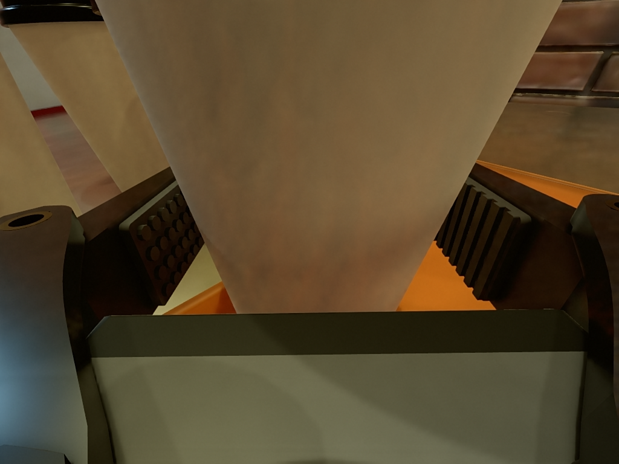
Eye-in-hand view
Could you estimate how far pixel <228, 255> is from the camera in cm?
5.5

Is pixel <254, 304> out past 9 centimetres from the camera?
no

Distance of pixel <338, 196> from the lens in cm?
3.8

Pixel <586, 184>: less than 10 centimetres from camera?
no

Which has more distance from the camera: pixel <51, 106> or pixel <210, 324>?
pixel <51, 106>

